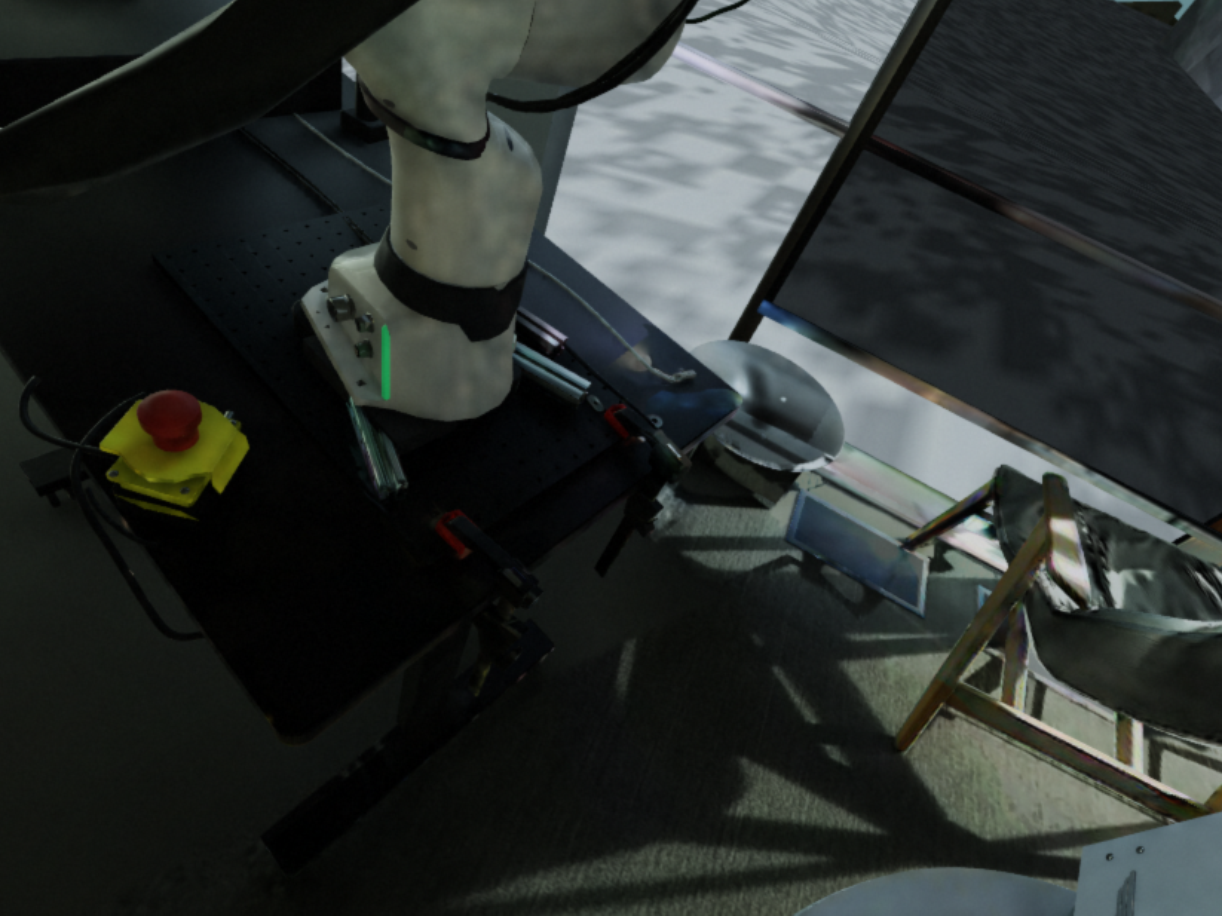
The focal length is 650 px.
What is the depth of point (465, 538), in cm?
53.3
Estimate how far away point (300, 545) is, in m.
0.52
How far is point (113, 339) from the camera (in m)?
0.60
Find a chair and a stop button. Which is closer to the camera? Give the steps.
Chair: at (1093, 569), depth ≈ 154.2 cm
Stop button: at (162, 463), depth ≈ 47.1 cm
Depths: 47.1 < 154.2
Answer: stop button
